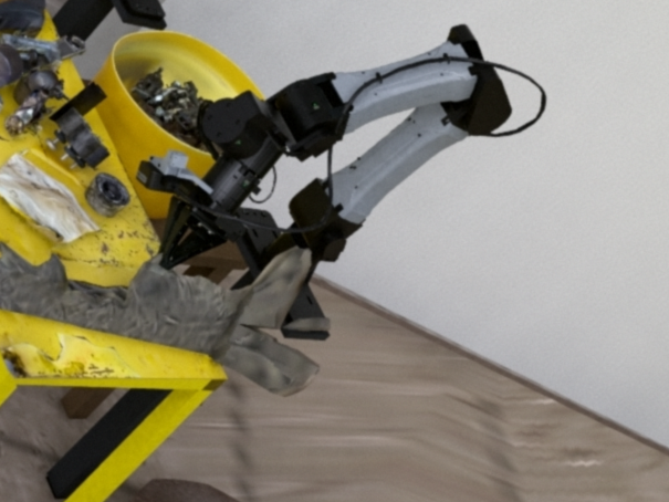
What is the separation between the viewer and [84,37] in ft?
10.232

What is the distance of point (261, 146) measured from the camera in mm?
2467

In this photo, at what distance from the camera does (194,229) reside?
98.77 inches

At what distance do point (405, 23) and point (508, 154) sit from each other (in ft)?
1.198

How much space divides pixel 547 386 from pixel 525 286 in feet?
0.964

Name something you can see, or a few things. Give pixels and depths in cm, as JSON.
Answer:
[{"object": "plastic bag", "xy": [32, 202], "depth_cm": 253.2}, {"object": "dark grey cloth rag", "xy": [160, 307], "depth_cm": 251.0}]

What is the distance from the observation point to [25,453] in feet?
10.050

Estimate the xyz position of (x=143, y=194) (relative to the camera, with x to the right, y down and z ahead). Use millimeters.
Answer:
(-259, -77, 2829)

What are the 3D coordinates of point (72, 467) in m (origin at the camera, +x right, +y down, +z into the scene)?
(-0.379, 0.313, 3.019)

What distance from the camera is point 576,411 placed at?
4234mm

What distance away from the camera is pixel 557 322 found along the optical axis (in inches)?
159.88

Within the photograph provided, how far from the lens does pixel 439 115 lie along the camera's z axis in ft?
8.643

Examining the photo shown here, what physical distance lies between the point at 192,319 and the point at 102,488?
290mm

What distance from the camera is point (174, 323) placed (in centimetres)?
253.0
